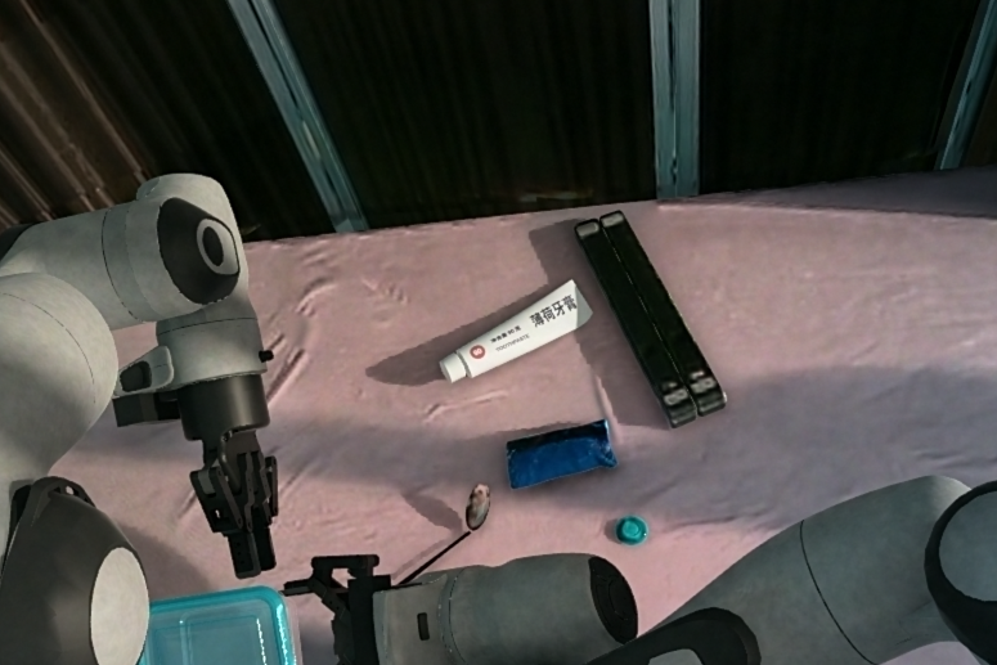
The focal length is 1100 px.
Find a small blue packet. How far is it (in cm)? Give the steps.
Position in the image: (526, 452)
Edge pixels: (506, 465), (609, 443)
Size in the image = sqrt((609 - 506)^2 + (465 - 443)^2) = 105 px
Actual size ≈ 10.7 cm
Depth = focal length * actual size / size in the image = 1100 * 10.7 / 105 = 112.1 cm
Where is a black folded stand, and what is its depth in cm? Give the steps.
Position in the image: (611, 268)
Edge pixels: (621, 330), (674, 303)
Size in the image = sqrt((674 - 621)^2 + (330 - 303)^2) = 59 px
Actual size ≈ 6.3 cm
Depth = focal length * actual size / size in the image = 1100 * 6.3 / 59 = 117.5 cm
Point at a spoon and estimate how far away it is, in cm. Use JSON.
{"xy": [476, 497], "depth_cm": 110.9}
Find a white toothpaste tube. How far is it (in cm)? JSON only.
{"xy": [519, 329], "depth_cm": 118.6}
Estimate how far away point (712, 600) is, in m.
0.741
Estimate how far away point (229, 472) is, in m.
0.936
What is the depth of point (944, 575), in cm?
60.7
